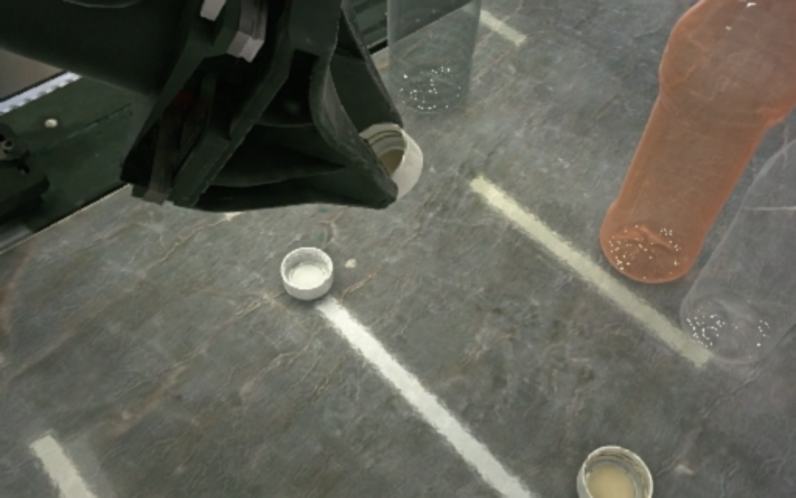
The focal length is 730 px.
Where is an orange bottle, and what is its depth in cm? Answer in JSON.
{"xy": [687, 171], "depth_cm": 37.9}
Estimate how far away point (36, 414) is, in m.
0.402
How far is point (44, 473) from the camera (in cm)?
38.2
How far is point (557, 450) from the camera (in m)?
0.396
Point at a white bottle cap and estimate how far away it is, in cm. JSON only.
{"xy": [307, 265], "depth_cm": 46.3}
